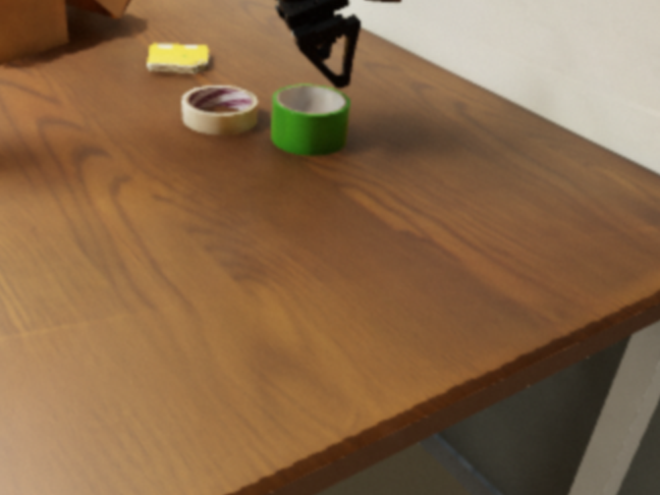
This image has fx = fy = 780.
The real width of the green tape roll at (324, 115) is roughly 3 inches.
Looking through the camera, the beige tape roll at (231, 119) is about 35 inches away.
